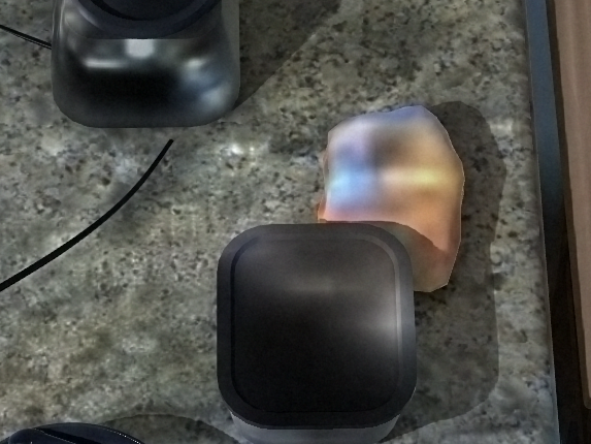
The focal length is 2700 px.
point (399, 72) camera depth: 218 cm
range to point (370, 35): 220 cm
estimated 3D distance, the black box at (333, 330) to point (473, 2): 37 cm
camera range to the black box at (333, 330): 198 cm
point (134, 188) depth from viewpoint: 212 cm
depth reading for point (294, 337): 198 cm
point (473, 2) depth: 222 cm
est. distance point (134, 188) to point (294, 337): 22 cm
